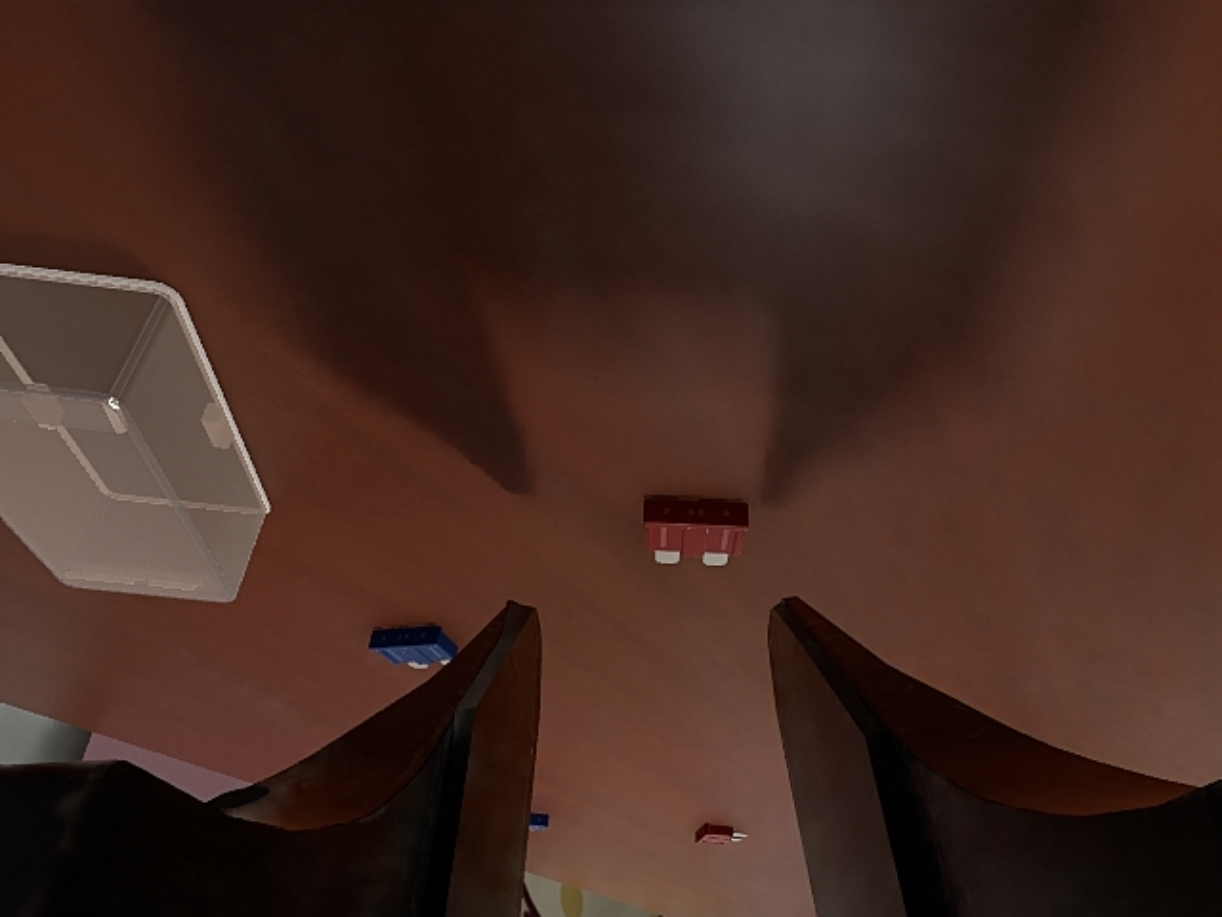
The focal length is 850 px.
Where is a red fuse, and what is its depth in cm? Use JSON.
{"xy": [686, 524], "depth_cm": 15.6}
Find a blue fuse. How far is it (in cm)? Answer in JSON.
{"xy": [396, 646], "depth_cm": 21.3}
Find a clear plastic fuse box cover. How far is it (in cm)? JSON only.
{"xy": [151, 459], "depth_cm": 12.0}
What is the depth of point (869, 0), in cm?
8.3
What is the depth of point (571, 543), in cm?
17.5
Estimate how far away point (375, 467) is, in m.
0.16
